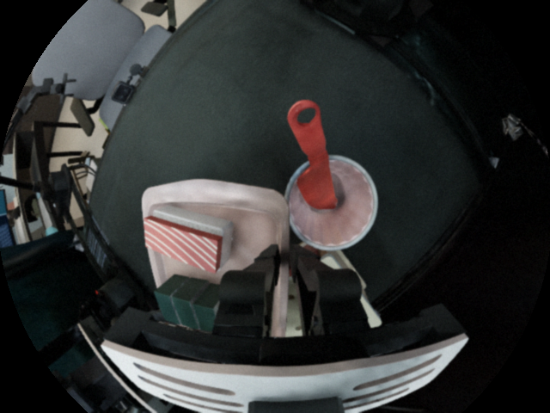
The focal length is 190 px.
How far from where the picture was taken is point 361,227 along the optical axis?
200mm

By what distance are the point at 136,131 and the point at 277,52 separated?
34.9 centimetres

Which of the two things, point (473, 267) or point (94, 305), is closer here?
point (473, 267)

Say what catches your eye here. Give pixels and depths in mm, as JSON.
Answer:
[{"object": "red utensil", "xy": [308, 181], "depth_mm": 208}, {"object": "white block", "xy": [227, 225], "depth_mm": 144}, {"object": "dark green block", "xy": [174, 282], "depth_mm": 163}]

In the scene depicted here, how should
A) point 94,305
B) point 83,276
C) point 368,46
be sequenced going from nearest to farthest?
point 368,46 < point 94,305 < point 83,276

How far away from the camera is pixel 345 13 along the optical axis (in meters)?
0.194

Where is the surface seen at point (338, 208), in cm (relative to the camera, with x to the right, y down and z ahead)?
(10.0, 0.3, 29.2)

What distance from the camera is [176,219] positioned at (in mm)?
140

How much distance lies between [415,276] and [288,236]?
0.318 m

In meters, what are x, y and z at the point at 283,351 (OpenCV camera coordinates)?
(0.002, 0.037, 0.039)

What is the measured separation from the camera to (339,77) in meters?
0.256

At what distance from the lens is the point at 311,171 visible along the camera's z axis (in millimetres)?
191

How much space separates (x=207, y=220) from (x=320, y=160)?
116mm

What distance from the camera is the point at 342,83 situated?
10.17 inches

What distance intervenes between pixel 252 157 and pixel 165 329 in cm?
28.5

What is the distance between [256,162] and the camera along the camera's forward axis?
1.015 feet

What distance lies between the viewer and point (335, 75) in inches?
10.12

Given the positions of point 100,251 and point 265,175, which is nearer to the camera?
point 265,175
